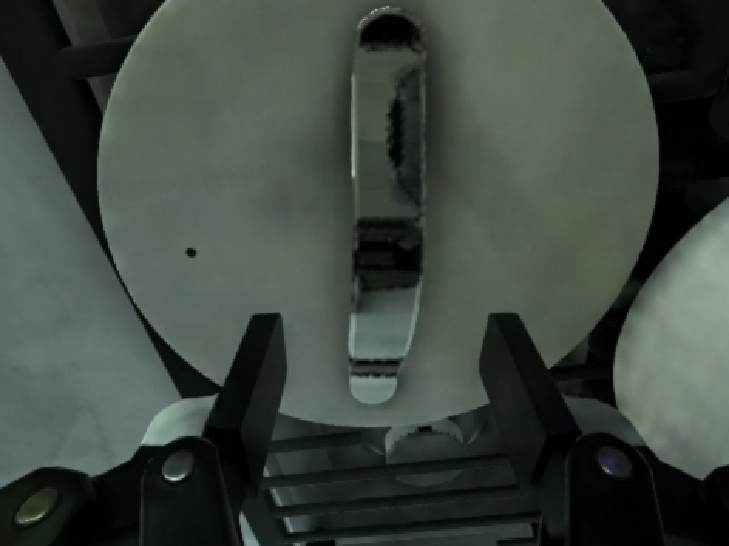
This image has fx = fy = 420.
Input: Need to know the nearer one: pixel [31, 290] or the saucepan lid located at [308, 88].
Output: The saucepan lid located at [308, 88].
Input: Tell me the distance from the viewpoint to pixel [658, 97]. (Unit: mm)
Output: Approx. 150 millimetres.
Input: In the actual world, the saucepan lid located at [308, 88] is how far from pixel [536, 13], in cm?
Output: Approx. 6.8 centimetres.
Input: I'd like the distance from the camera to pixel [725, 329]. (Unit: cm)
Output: Approx. 13.3 centimetres.
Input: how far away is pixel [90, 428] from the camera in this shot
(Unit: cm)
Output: Approx. 30.3 centimetres.
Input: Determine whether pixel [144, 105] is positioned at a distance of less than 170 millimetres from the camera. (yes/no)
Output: Yes.
